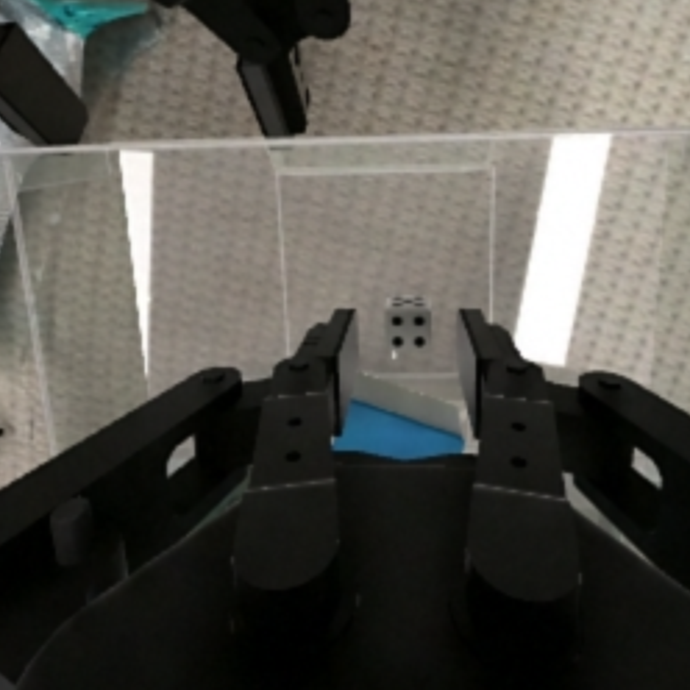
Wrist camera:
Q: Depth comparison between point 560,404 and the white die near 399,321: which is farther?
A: Of point 560,404 and the white die near 399,321, the one farther from the camera is the white die near 399,321.
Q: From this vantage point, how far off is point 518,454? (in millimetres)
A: The camera's distance to point 518,454 comes out to 77 millimeters.
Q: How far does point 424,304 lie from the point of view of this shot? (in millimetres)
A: Point 424,304 has a depth from the camera of 164 millimeters.
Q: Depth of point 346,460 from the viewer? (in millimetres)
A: From the viewpoint of this photo, point 346,460 is 90 millimeters away.
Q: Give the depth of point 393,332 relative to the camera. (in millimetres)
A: The camera sees point 393,332 at a depth of 165 millimeters.
